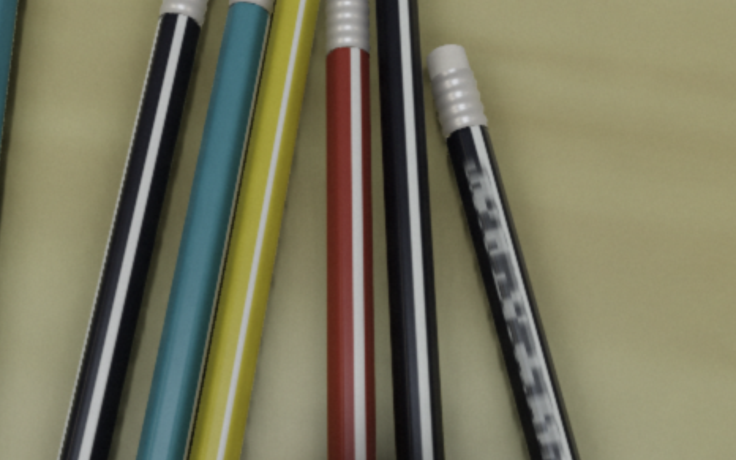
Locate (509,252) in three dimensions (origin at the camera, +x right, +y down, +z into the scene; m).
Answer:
(0.021, 0.003, 0.155)

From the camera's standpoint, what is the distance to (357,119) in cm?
16.1

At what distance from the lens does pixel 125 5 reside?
0.175 metres

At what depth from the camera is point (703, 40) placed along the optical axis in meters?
0.176

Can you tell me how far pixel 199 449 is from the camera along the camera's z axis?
5.66 inches

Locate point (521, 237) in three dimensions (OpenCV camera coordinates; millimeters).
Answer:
(24, 1, 163)

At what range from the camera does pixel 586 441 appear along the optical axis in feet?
0.500

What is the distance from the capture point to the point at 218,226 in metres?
0.155

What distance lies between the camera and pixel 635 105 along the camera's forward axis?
171mm

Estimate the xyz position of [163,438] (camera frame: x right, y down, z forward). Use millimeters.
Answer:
(-29, 30, 144)

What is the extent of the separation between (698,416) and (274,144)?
3.02 inches

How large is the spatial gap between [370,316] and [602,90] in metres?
0.056

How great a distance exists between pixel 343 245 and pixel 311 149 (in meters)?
0.021

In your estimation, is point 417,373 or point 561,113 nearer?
point 417,373

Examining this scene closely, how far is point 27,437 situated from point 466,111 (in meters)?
0.083

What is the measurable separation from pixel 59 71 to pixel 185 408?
63 millimetres

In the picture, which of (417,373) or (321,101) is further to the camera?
(321,101)

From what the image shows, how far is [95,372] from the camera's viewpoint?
14.7 centimetres

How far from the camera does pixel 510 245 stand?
0.155 meters

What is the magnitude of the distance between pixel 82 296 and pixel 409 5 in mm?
70

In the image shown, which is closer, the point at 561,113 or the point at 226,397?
the point at 226,397
